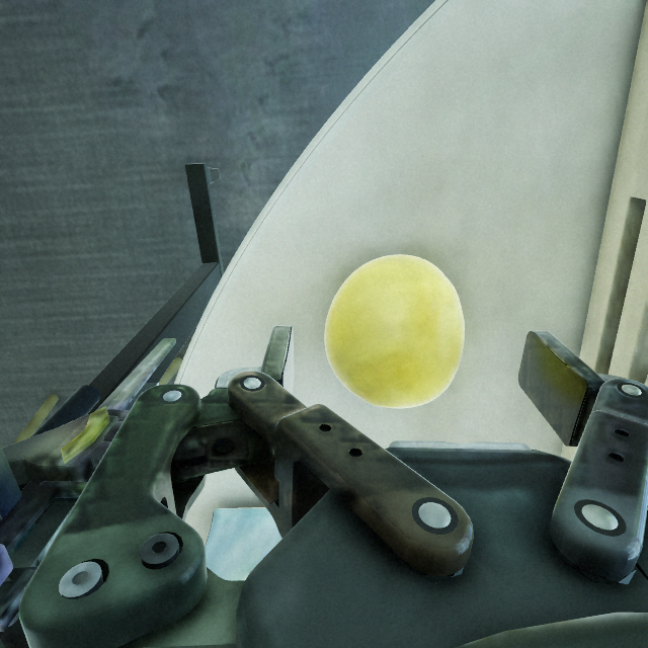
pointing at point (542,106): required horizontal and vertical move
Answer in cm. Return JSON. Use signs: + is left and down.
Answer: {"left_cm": -5.2, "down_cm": -8.2}
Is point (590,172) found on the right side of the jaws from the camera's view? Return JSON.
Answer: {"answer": true}
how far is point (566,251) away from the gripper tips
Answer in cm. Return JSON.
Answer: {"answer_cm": 8.5}
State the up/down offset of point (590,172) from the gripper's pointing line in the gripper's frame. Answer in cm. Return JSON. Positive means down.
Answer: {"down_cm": -5.8}
